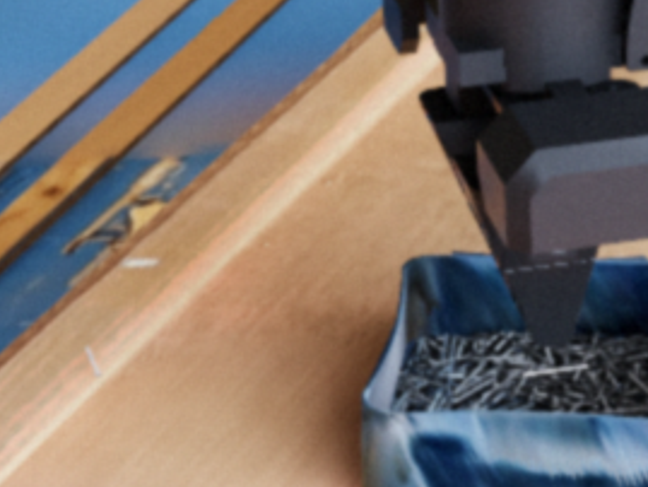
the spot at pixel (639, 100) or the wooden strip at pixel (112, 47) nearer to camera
The spot at pixel (639, 100)
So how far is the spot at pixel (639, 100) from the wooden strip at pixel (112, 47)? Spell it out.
One thousand three hundred fourteen millimetres
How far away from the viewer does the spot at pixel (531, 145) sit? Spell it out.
Six hundred eighty-two millimetres
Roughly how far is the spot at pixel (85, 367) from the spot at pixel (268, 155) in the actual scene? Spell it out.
One hundred seventy-seven millimetres
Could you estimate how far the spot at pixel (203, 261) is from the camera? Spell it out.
Nine hundred eighteen millimetres
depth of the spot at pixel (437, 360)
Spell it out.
Eight hundred thirty-five millimetres
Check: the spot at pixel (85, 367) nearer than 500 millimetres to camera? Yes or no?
No
